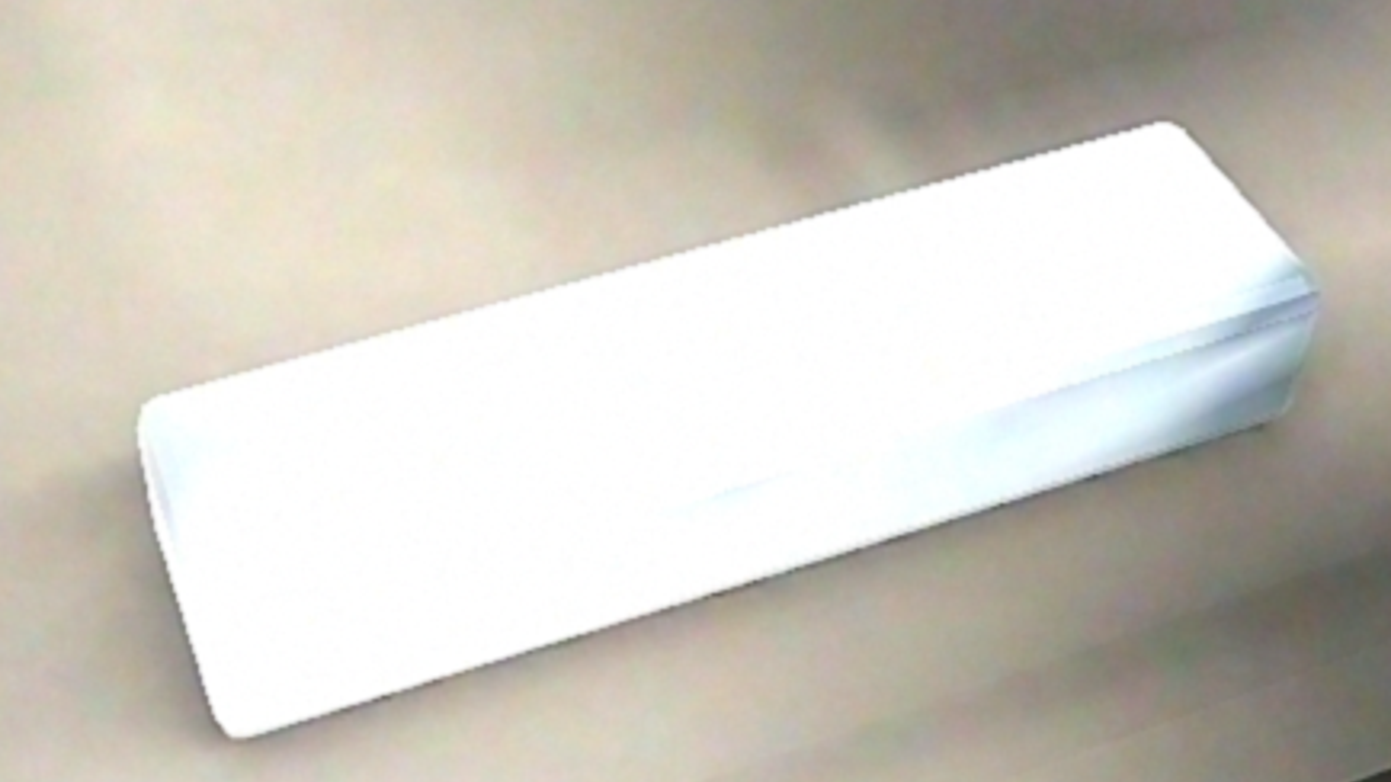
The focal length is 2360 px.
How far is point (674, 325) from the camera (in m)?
0.48
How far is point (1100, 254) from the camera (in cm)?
49.7
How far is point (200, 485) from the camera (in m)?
0.45
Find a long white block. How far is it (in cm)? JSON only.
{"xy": [386, 463], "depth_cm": 45.5}
